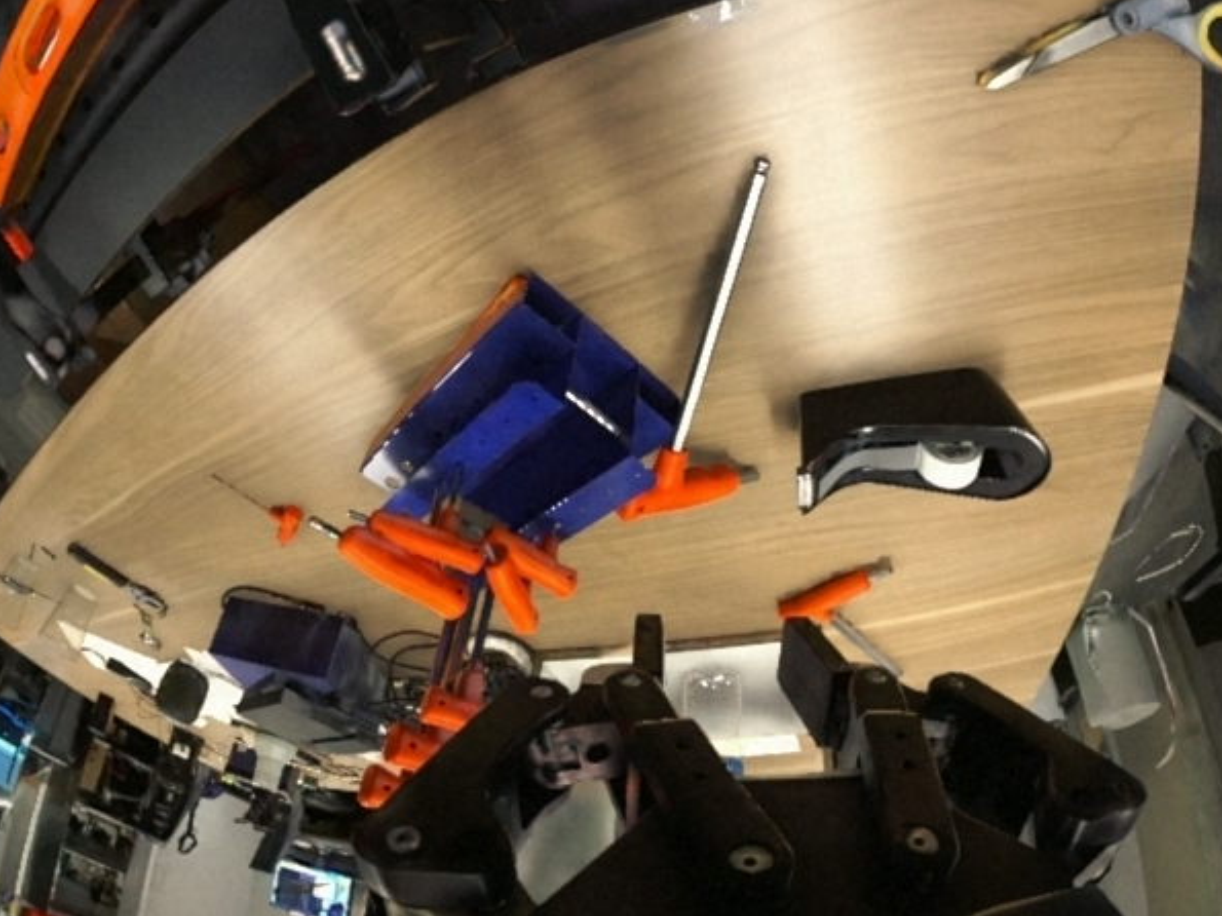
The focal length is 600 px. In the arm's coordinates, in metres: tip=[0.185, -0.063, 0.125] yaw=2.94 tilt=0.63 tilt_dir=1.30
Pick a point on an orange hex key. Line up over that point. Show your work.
Orange hex key: pixel (686, 487)
Going straight down, the gripper lands at: (702, 281)
Gap right in the image ≈ 0.003 m
Gap up in the image ≈ -0.117 m
Image right, in the arm's axes = (cos(yaw), sin(yaw)) = (cos(2.94), sin(2.94)) = (-0.980, 0.200)
Image up, in the arm's axes = (-sin(yaw), cos(yaw)) = (-0.200, -0.980)
Move = gap right · image right + gap up · image up = 0.003 · (-0.980, 0.200) + (-0.117) · (-0.200, -0.980) = (0.020, 0.115) m
Target = tip + move = (0.185, -0.063) + (0.020, 0.115) = (0.205, 0.052) m
Length of the move = √(0.020² + 0.115²) = 0.117 m
Lined up to begin with (within 0.02 m)? 0.117 ≥ 0.02, so no
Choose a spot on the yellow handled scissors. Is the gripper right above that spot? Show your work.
Yellow handled scissors: pixel (1038, 62)
Going straight down, the gripper lands at: (702, 281)
Gap right in the image ≈ 0.144 m
Gap up in the image ≈ 0.162 m
Image right, in the arm's axes = (cos(yaw), sin(yaw)) = (cos(2.94), sin(2.94)) = (-0.980, 0.200)
Image up, in the arm's axes = (-sin(yaw), cos(yaw)) = (-0.200, -0.980)
Move = gap right · image right + gap up · image up = 0.144 · (-0.980, 0.200) + 0.162 · (-0.200, -0.980) = (-0.174, -0.130) m
Target = tip + move = (0.185, -0.063) + (-0.174, -0.130) = (0.011, -0.193) m
Length of the move = √((-0.174)² + (-0.130)²) = 0.217 m
Lined up (within 0.02 m)? 0.217 ≥ 0.02, so no
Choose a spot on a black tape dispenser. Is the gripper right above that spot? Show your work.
Black tape dispenser: pixel (947, 456)
Going straight down, the gripper lands at: (702, 281)
Gap right in the image ≈ 0.150 m
Gap up in the image ≈ -0.057 m
Image right, in the arm's axes = (cos(yaw), sin(yaw)) = (cos(2.94), sin(2.94)) = (-0.980, 0.200)
Image up, in the arm's axes = (-sin(yaw), cos(yaw)) = (-0.200, -0.980)
Move = gap right · image right + gap up · image up = 0.150 · (-0.980, 0.200) + (-0.057) · (-0.200, -0.980) = (-0.136, 0.086) m
Target = tip + move = (0.185, -0.063) + (-0.136, 0.086) = (0.049, 0.023) m
Length of the move = √((-0.136)² + 0.086²) = 0.161 m
Lined up (within 0.02 m)? 0.161 ≥ 0.02, so no
